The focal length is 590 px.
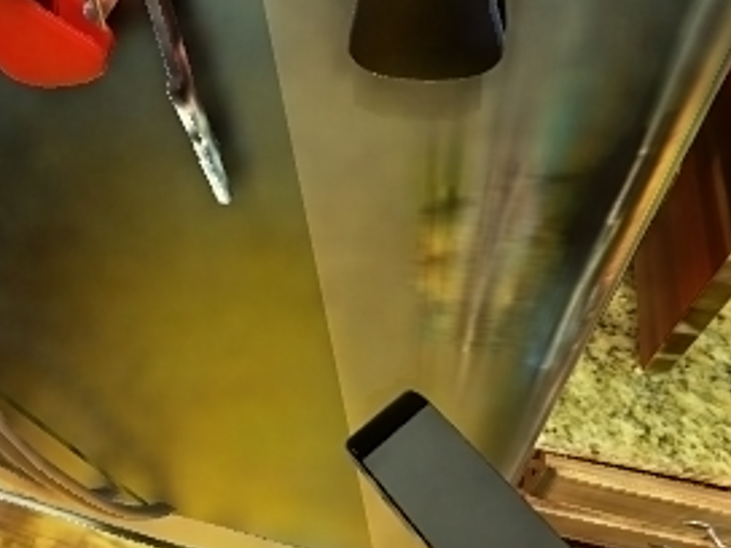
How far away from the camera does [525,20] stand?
0.145m

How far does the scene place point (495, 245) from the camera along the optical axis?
21.8cm

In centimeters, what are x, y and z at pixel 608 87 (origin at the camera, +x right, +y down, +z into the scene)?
(5.8, -4.8, 15.8)

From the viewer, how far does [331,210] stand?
0.213m

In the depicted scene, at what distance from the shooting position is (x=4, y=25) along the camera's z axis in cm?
13.0

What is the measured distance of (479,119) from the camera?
171 mm

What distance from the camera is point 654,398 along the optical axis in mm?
728

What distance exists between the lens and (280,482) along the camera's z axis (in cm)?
55.6

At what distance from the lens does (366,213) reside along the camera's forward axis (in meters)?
0.211

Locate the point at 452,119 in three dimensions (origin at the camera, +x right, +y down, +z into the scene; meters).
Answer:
(0.022, -0.045, 0.172)

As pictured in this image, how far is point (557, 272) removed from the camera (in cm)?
22.5
